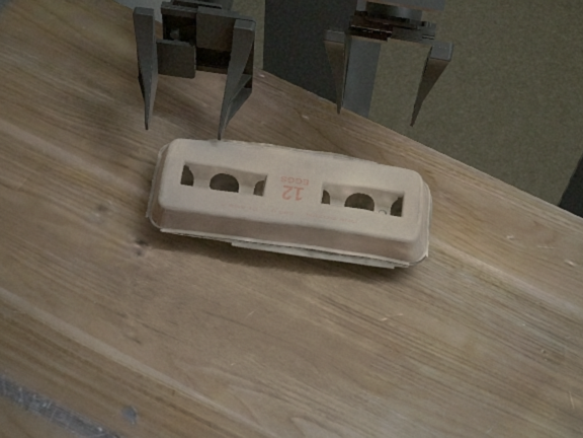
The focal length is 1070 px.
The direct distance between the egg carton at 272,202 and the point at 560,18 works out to 161.6 centimetres.
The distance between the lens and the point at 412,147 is 123.9 centimetres.
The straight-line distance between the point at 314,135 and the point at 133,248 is 25.0 centimetres.
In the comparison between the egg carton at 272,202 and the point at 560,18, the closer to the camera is the egg carton at 272,202.
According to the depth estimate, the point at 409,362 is 110.0 centimetres from the camera.
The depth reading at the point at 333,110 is 126.2 centimetres.
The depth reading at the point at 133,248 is 115.3 centimetres.
